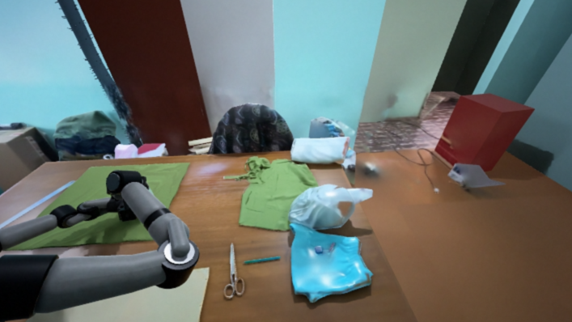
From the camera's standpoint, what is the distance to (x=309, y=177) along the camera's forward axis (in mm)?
1069

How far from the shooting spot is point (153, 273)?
0.43 meters

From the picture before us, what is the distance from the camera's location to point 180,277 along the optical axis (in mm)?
464

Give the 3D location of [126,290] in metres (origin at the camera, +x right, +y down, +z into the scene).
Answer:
(-0.289, 0.237, 0.407)

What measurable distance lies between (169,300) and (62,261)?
368mm

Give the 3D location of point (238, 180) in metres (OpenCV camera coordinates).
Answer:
(-0.231, 0.093, 1.066)

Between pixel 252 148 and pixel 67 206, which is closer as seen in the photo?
pixel 67 206

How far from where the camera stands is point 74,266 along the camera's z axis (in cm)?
36.8

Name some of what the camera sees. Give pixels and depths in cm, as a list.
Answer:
- white folded cloth (308, 154): 114.2 cm
- green fabric (264, 205): 92.8 cm
- blue plastic bag (336, 267): 71.0 cm
- silver scissors (234, 270): 71.0 cm
- dark patterned furnishing (251, 123): 120.9 cm
- ruler (16, 216): 90.5 cm

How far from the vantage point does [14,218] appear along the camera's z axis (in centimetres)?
89.5

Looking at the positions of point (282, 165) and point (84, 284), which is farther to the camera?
point (282, 165)

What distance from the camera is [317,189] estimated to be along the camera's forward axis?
2.791 ft

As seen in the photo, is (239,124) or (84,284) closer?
(84,284)

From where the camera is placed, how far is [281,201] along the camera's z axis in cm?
94.9

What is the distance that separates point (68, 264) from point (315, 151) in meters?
0.97

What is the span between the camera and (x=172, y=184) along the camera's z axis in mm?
1043

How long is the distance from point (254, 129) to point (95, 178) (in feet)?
2.65

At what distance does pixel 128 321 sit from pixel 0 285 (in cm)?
39.6
